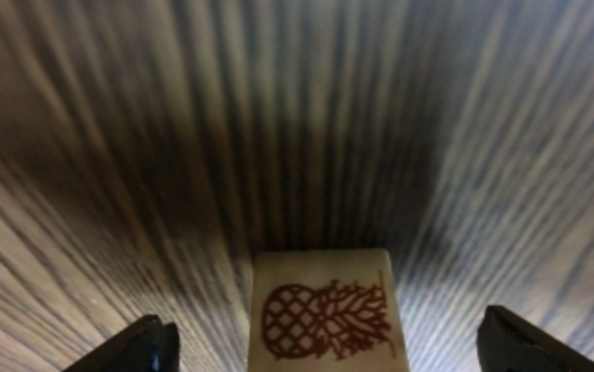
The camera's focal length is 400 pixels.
- Could you figure out which of the point at (x=124, y=164) and the point at (x=6, y=315) is farther away?
= point at (x=6, y=315)
- Determine whether the point at (x=280, y=356) is located at a distance greater than 4.8 centimeters from the camera. Write 1 for yes and 0 for no.
= 1
- What's the depth of the point at (x=218, y=196) in this frame? Report lengths in cm.
= 7.6
- Depth of the point at (x=60, y=209) from the viewer? Report lengths in cm.
= 7.8
